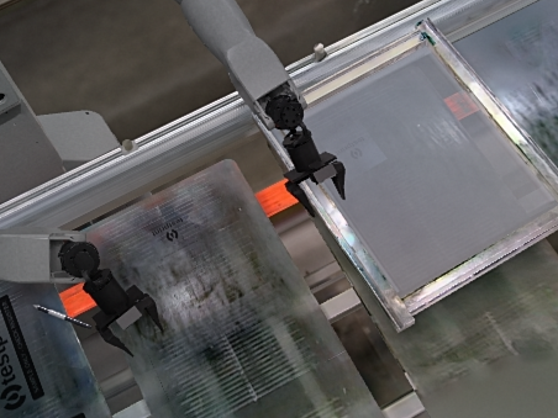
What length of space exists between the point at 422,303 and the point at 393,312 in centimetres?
6.1

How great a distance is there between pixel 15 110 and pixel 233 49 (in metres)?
0.477

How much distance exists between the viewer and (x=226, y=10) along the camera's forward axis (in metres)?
1.677

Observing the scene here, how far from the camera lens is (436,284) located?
1.651 meters

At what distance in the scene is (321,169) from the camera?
1602 millimetres

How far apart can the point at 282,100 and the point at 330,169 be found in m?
0.164

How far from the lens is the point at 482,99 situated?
1832mm

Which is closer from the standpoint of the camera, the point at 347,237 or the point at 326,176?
the point at 326,176

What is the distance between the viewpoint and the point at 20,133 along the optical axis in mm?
1801

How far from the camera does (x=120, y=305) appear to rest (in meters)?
1.523

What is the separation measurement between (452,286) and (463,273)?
36mm

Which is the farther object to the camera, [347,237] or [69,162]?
[69,162]

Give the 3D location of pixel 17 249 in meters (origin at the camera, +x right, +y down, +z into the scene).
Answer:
(-0.469, 0.074, 1.500)

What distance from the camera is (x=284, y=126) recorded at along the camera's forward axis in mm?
1634

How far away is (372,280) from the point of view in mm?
1680

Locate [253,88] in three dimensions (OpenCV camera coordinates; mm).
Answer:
(-49, -235, 1634)
